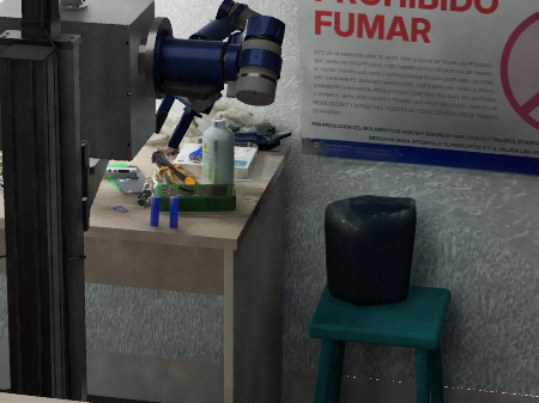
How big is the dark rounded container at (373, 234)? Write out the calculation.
Physical span ≈ 26.1 cm
Edges: (370, 194), (370, 306)
Span in pixels = 306 - 194 = 112 px
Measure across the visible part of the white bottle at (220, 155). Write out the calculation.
Physical span ≈ 7.0 cm
Edges: (202, 155), (234, 155)
Span in pixels = 234 - 202 = 32 px
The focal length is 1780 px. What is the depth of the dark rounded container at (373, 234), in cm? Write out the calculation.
Distance from the camera = focal length * physical span / span in pixels = 1780 * 26.1 / 112 = 414.8 cm
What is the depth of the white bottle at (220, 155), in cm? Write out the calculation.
Distance from the camera = focal length * physical span / span in pixels = 1780 * 7.0 / 32 = 389.4 cm
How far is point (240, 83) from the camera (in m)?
3.260
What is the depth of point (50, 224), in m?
3.189
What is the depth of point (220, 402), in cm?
446.9
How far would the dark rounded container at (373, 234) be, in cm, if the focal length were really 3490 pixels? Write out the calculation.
Distance from the camera = focal length * physical span / span in pixels = 3490 * 26.1 / 112 = 813.3 cm
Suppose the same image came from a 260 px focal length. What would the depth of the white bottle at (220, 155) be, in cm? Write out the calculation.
Distance from the camera = focal length * physical span / span in pixels = 260 * 7.0 / 32 = 56.9 cm
